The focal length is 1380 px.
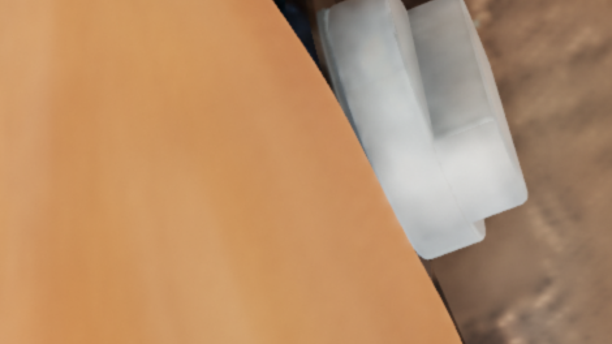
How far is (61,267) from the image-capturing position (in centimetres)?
6.4

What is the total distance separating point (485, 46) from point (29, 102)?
0.096 meters

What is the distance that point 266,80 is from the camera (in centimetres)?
6.7

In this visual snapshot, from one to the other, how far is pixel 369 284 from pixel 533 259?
0.102m

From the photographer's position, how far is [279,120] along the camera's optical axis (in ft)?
0.218

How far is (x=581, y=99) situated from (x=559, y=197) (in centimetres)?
1.3

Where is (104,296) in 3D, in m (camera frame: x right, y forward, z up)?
(-0.009, 0.063, -0.006)

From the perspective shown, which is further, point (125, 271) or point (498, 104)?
point (498, 104)

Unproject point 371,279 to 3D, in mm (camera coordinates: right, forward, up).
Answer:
(3, 68, -5)

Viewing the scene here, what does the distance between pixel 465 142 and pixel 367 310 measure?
6.1 cm

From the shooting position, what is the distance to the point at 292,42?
71 mm

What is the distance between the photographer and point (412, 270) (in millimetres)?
72

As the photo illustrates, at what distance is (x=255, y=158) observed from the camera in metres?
0.065

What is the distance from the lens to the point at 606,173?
161mm

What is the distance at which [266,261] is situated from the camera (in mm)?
64
